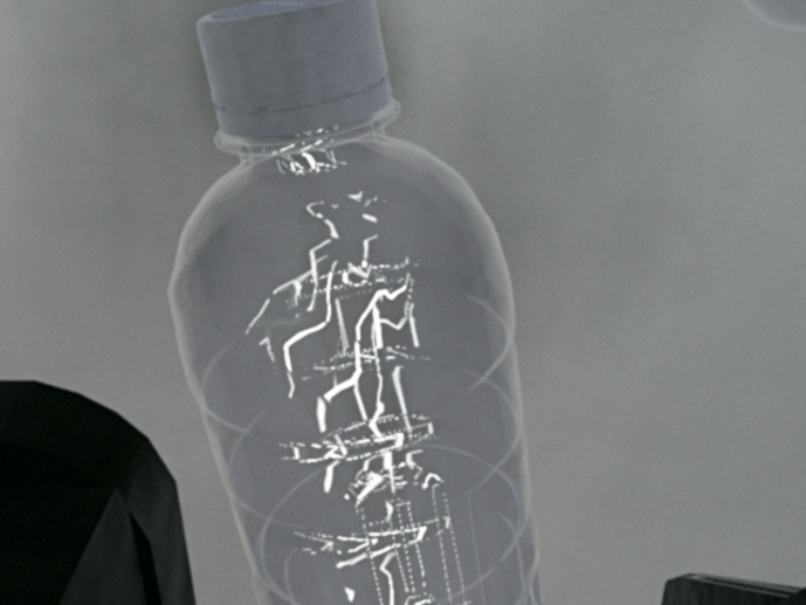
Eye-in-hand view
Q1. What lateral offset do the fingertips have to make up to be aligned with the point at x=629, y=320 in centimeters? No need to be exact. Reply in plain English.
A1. The lateral shift required before the jaws line up with the point at x=629, y=320 is 6 cm right.

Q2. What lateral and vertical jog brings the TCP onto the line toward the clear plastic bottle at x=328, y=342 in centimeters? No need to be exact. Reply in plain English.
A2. Aiming the tool tip at the clear plastic bottle at x=328, y=342 without moving forward requires 1 cm left and 4 cm up.

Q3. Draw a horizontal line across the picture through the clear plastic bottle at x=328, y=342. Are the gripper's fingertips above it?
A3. No.

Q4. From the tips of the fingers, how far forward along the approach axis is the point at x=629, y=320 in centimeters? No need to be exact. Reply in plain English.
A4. Depth-wise, along the approach, the point at x=629, y=320 lies in front of the fingers by 8 cm.

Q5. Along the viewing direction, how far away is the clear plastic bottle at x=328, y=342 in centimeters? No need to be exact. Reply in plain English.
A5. The depth at the clear plastic bottle at x=328, y=342 is 13 cm.

